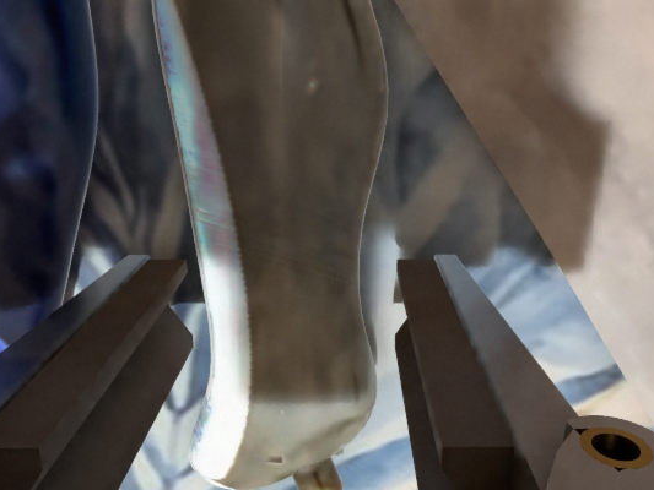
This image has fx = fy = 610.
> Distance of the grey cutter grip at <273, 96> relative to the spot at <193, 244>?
distance from the spot at <193, 244> to the grey cutter grip at <273, 96> is roughly 4.4 cm
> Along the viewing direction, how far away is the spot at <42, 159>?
The range from the camera to the spot at <42, 159> is 11.0 cm.
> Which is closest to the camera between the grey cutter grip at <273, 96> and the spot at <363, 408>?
Looking at the grey cutter grip at <273, 96> and the spot at <363, 408>, what sits nearer the lens is the grey cutter grip at <273, 96>.
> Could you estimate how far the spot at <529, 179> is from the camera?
The estimated depth of the spot at <529, 179> from the camera is 12.3 cm.
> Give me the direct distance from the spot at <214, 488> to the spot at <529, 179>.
distance from the spot at <214, 488> to the spot at <529, 179> is roughly 11.9 cm
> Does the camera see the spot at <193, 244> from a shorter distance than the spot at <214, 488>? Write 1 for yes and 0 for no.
1
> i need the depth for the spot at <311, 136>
Seen from the camera, the spot at <311, 136> lies at a depth of 10.8 cm.
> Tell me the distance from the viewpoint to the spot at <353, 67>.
The depth of the spot at <353, 67> is 10.3 cm.
